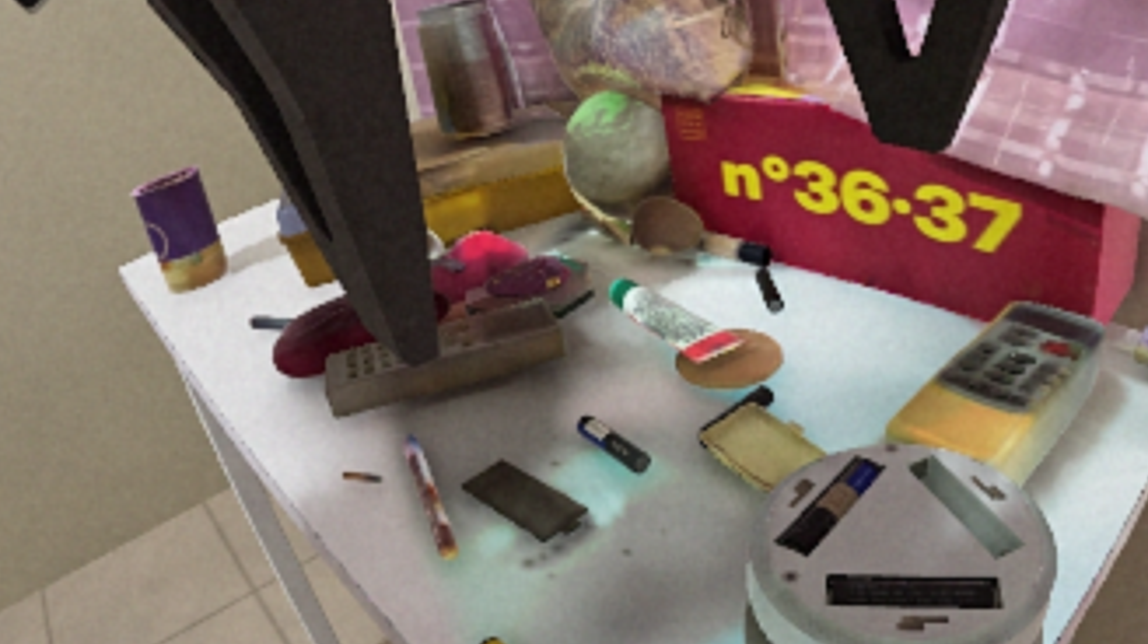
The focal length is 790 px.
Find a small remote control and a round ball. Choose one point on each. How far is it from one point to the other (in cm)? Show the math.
Small remote control: at (351, 369), depth ≈ 42.9 cm
Round ball: at (596, 169), depth ≈ 53.0 cm
Difference across the image ≈ 20.2 cm
Depth difference = 53.0 − 42.9 = 10.1 cm
Distance = √(difference across the image² + depth difference²) = √(20.2² + 10.1²) = 22.6 cm
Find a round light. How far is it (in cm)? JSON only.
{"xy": [967, 509], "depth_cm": 21.0}
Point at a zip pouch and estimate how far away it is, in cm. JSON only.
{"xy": [649, 26], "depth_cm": 45.6}
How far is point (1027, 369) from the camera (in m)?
0.283
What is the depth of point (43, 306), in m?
1.388
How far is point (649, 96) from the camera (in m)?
0.527
